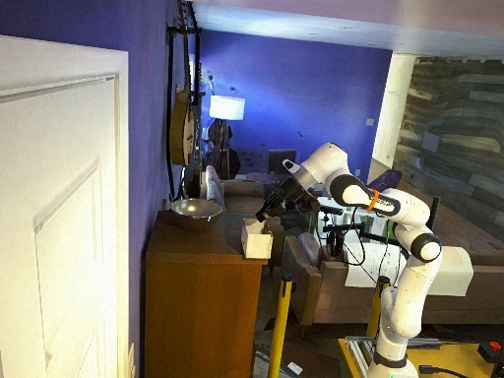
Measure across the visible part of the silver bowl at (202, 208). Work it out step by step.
Actual size: about 17.3 cm
Opposite edges: (172, 214), (220, 214)
Size in pixels = 220 - 172 = 48 px
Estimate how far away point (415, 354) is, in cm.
187.7
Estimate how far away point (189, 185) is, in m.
2.59
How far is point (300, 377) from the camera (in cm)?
269.9
